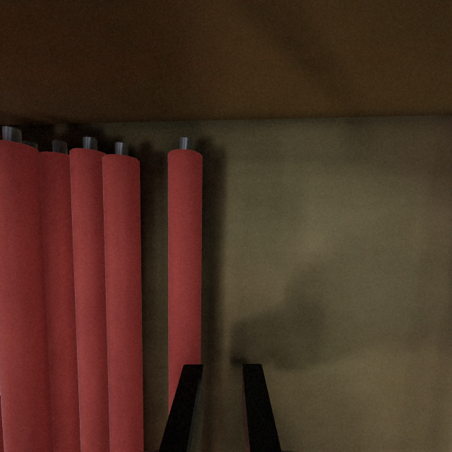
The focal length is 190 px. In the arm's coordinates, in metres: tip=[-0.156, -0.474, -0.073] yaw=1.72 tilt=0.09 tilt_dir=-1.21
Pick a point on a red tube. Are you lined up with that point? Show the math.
Red tube: pixel (119, 210)
Where the gripper would land: (226, 356)
Offset right in the picture: about -0.043 m
Offset up in the picture: about 0.071 m
Picture right, in the arm's axes = (cos(yaw), sin(yaw)) = (cos(1.72), sin(1.72)) = (-0.149, 0.989)
Picture up, in the arm's axes = (-sin(yaw), cos(yaw)) = (-0.989, -0.149)
Move = offset right * picture right + offset up * picture up = -0.043 * (-0.149, 0.989) + 0.071 * (-0.989, -0.149) = (-0.064, -0.053) m
Target = tip + move = (-0.156, -0.474) + (-0.064, -0.053) = (-0.220, -0.527) m
Distance to move = sqrt((-0.064)^2 + (-0.053)^2) = 0.083 m
Lined up (within 0.02 m)? 0.083 >= 0.02, so no
